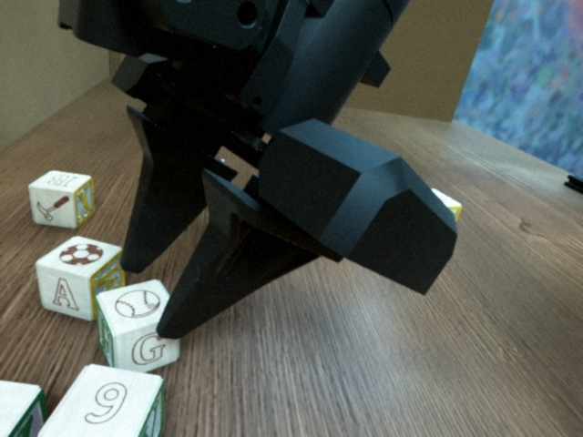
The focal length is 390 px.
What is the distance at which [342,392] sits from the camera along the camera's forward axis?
18.9 cm

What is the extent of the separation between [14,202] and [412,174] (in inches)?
12.22

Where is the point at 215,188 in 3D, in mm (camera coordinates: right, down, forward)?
(-24, -9, 123)

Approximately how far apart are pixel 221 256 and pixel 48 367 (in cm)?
10.8

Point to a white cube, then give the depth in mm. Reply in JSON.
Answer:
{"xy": [56, 209], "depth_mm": 268}

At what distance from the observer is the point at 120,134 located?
0.473 m

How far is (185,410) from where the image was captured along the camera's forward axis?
167mm

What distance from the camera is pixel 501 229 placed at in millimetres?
403

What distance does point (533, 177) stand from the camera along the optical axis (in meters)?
0.613

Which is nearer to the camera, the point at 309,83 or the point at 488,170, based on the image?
the point at 309,83

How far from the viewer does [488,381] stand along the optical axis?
0.211 metres

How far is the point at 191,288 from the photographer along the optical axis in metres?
0.143

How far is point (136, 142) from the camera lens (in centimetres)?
45.6

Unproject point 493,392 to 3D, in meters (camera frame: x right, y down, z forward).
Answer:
(0.106, 0.092, 0.204)

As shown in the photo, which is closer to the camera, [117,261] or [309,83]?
[309,83]

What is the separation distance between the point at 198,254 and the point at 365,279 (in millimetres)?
165

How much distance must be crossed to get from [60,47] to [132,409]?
53.7 centimetres

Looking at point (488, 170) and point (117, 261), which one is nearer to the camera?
point (117, 261)
